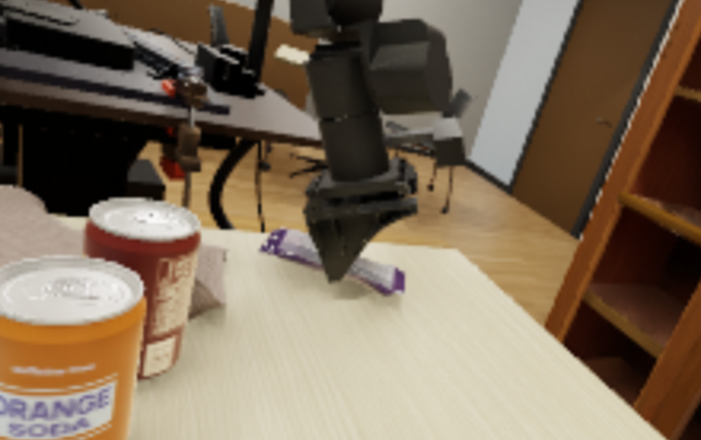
Please report the distance between the lens and pixel (211,314). 17.1 inches
Straight-line distance, the orange soda can located at (23,416) to pixel (508,428)? 11.5 inches
Camera distance of pixel (313,403)? 13.9 inches
